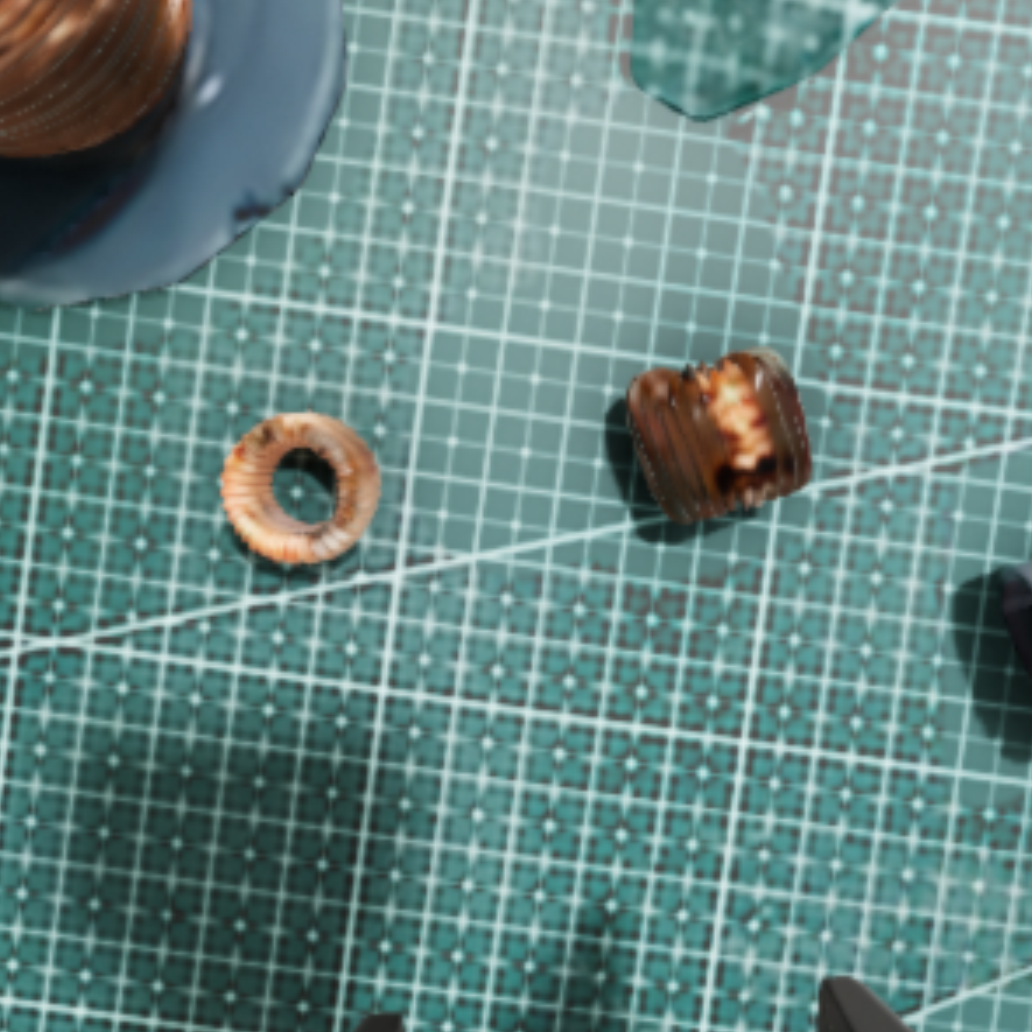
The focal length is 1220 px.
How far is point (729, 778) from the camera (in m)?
0.167
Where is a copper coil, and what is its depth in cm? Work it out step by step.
Pixel: (334, 446)
Opposite edges: (224, 488), (377, 488)
Span in the image = 377 − 224 = 153 px
True span ≈ 1.9 cm
Distance from the camera = focal length × true span / span in the image = 1220 × 1.9 / 153 = 15.2 cm
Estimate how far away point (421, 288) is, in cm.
16.4
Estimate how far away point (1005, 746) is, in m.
0.167
